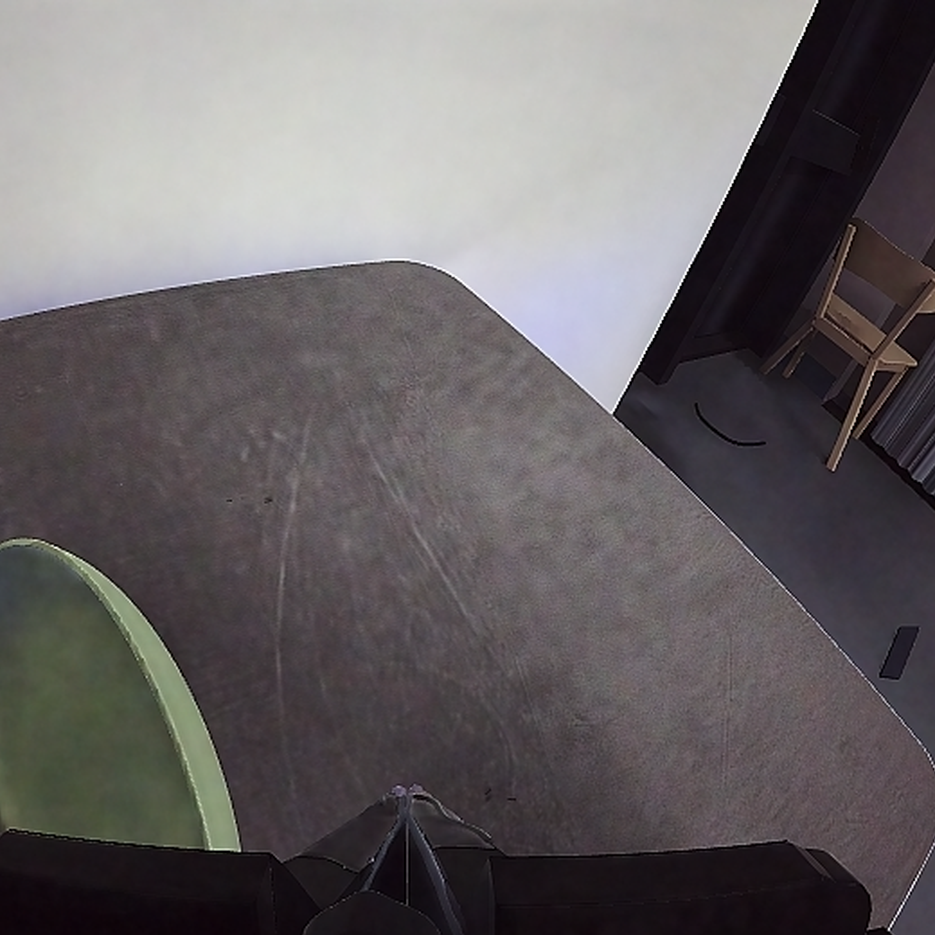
Horizontally, the spot at (114, 612) is offset from the gripper to the left.
Measured along the approach axis, the fingertips are short of the spot at (114, 612) by 67 mm.
In the wrist camera frame, the gripper points at the spot at (114, 612) by going up.
